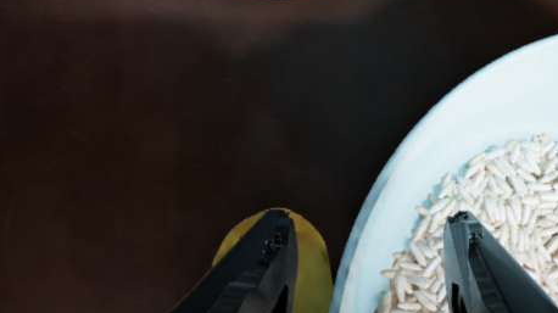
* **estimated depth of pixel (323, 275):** 130 mm
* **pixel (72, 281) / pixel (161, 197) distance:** 26 mm
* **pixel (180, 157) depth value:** 133 mm
